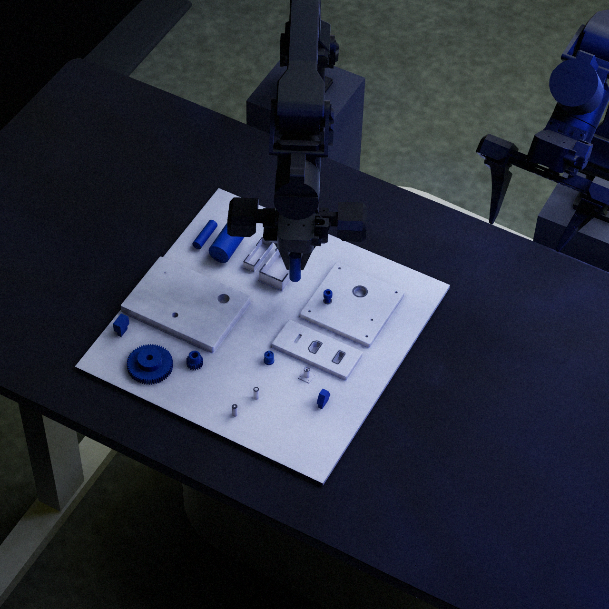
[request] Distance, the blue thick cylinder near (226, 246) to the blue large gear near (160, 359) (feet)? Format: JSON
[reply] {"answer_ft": 0.7}
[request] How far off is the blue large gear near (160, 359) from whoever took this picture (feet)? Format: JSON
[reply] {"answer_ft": 7.0}
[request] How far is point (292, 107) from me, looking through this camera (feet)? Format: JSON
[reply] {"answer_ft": 6.6}
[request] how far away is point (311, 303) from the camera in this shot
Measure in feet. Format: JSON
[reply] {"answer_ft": 7.3}
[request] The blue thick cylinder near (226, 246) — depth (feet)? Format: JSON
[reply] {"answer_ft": 7.4}
